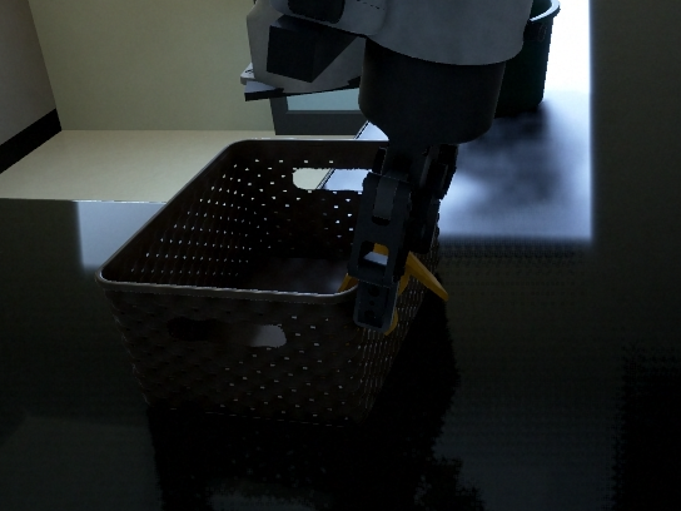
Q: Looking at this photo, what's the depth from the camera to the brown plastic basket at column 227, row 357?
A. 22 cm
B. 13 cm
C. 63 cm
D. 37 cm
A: C
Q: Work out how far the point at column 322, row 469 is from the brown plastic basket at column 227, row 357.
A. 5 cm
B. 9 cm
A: B
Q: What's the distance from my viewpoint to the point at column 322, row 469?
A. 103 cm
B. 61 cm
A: B
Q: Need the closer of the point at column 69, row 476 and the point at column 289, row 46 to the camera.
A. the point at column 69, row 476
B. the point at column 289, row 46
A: B
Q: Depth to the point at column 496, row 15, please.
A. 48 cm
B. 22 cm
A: A
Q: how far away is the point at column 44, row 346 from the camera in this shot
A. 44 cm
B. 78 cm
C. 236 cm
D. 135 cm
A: B
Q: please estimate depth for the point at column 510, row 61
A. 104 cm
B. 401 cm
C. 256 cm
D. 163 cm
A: A
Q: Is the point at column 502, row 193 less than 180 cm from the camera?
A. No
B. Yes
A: B
